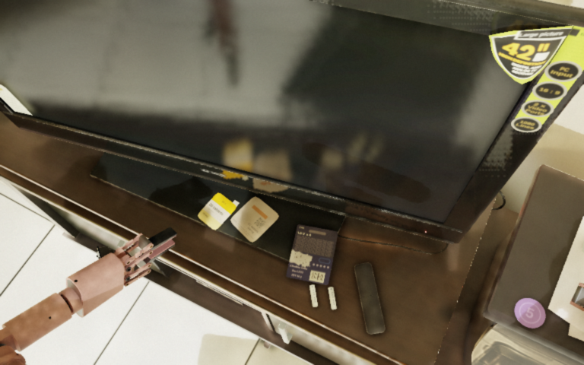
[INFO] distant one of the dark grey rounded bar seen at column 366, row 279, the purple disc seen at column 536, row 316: the dark grey rounded bar
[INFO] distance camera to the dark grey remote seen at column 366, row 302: 103 cm
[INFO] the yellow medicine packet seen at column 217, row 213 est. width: 7 cm
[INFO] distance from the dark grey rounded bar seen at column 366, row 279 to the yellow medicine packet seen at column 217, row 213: 34 cm
